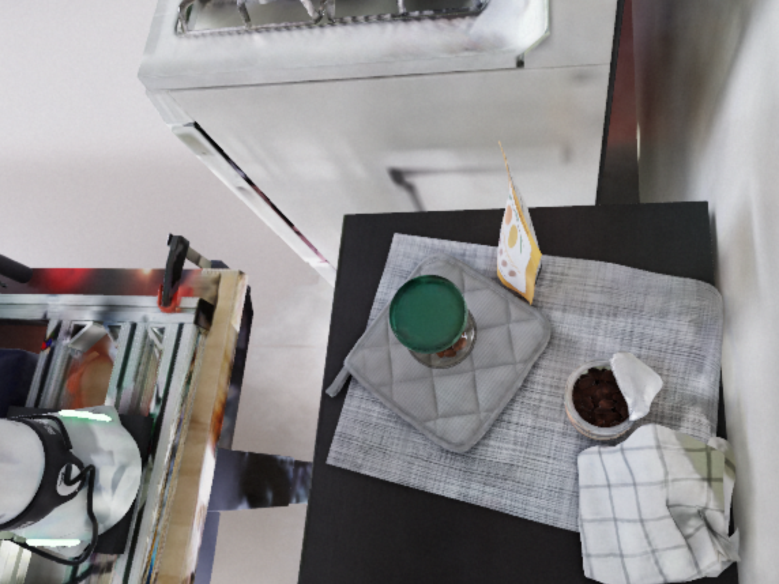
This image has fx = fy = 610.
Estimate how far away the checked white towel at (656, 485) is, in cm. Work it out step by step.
Physical span ≈ 17.0 cm
Endpoints: (653, 423), (662, 583)
Apparent span = √((662 − 653)² + (583 − 423)²) = 160 px
Distance from the camera = focal length × physical span / apparent span = 610 × 17.0 / 160 = 64.8 cm
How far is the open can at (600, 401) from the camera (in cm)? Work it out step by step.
Physical span ≈ 10.6 cm
Endpoints: (574, 428), (641, 361)
Apparent span = √((641 − 574)² + (428 − 361)²) = 95 px
Distance from the camera = focal length × physical span / apparent span = 610 × 10.6 / 95 = 68.1 cm
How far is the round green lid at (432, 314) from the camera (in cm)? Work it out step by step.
Physical span ≈ 9.1 cm
Endpoints: (389, 314), (468, 314)
Apparent span = 468 − 389 = 79 px
Distance from the camera = focal length × physical span / apparent span = 610 × 9.1 / 79 = 70.3 cm
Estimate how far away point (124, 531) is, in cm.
76.9
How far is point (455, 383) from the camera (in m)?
0.764
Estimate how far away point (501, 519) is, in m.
0.716
